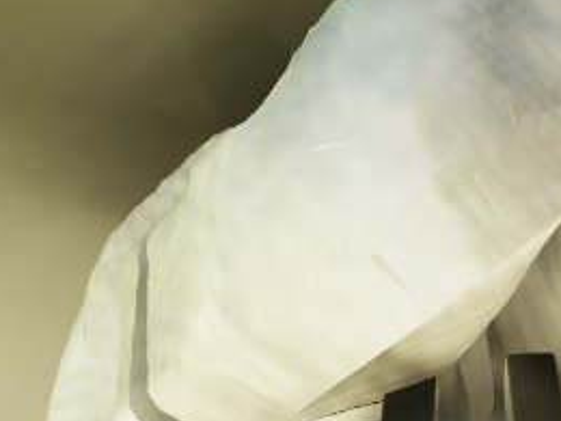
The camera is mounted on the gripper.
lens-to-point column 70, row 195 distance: 27.8 cm.
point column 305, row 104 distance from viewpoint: 14.9 cm.
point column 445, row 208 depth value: 14.8 cm.
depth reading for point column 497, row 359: 19.5 cm.
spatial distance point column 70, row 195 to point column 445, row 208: 14.2 cm.
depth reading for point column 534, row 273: 19.1 cm.
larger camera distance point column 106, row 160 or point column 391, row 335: Point column 106, row 160.
